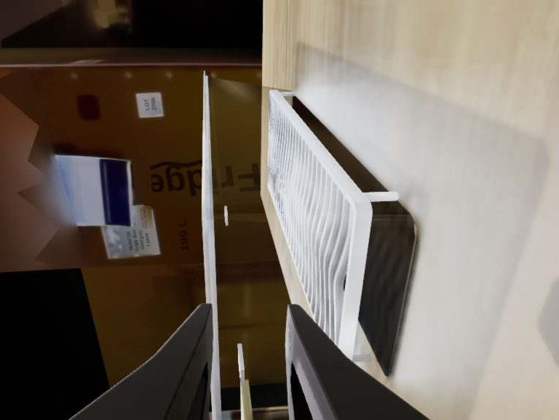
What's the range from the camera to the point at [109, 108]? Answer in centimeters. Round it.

roughly 106 centimeters

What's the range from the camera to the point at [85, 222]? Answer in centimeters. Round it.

roughly 119 centimeters

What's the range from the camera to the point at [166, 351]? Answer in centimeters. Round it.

roughly 8 centimeters

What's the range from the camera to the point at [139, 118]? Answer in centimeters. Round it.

roughly 109 centimeters

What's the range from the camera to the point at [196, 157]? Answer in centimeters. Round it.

roughly 115 centimeters

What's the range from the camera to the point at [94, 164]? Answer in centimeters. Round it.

roughly 112 centimeters

